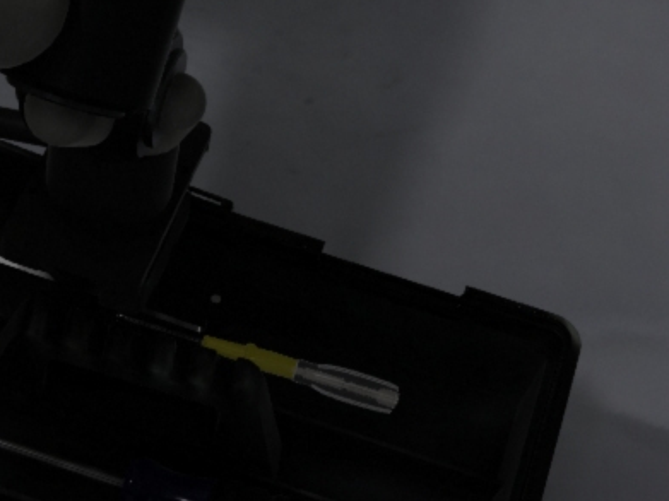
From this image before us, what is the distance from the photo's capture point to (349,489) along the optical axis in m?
0.956

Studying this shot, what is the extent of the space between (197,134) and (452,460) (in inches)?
7.92

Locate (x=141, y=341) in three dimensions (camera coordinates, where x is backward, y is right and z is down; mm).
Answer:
(-924, -88, 41)

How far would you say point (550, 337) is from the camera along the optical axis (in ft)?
3.200

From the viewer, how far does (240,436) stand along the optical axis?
928 millimetres

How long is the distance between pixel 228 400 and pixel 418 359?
0.127 meters

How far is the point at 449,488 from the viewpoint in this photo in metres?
0.965

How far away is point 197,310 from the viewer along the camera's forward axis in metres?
1.009

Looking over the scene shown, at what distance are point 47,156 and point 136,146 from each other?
0.402 ft

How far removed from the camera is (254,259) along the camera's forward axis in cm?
98.6

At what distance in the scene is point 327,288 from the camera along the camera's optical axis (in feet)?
3.235

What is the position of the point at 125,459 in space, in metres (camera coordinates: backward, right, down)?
(-0.948, -0.098, 0.098)

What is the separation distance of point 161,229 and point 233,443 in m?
0.111

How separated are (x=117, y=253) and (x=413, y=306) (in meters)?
0.170

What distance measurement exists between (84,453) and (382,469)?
142mm

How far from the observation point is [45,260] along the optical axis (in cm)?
87.4

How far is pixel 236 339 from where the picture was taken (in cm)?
100.1

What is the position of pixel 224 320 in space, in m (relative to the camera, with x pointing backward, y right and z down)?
(-1.007, -0.055, 0.035)
